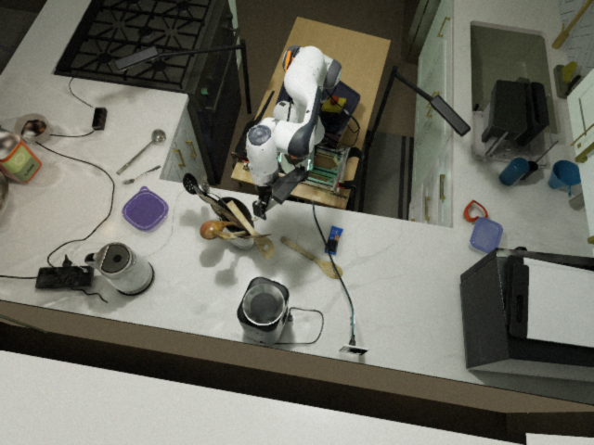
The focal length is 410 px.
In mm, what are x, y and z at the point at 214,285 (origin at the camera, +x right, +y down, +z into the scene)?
(-330, 252, 1630)

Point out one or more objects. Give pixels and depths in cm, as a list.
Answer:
- small dish (41, 137): 185.5 cm
- white rectangular sheet (551, 295): 130.7 cm
- black microwave (487, 334): 138.9 cm
- cabinet door (423, 154): 263.0 cm
- purple lid (134, 210): 169.5 cm

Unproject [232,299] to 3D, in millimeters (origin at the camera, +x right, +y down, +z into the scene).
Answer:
(-255, 307, 1607)

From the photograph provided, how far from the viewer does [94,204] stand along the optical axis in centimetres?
176.1

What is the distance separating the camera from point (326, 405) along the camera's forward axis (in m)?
2.29

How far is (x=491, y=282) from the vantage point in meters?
1.40

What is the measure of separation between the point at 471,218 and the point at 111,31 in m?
2.10

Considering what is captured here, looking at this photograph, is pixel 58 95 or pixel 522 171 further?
pixel 58 95

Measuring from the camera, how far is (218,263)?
5.476 ft

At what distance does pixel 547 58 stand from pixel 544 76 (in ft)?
0.34

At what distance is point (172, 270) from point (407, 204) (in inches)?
71.16

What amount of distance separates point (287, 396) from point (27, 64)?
7.385 ft

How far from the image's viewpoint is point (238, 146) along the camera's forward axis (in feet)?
7.03

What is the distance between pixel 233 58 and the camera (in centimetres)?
269.0

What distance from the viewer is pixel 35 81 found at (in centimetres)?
204.2

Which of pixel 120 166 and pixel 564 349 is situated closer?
pixel 564 349

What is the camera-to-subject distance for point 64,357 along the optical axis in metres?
2.34
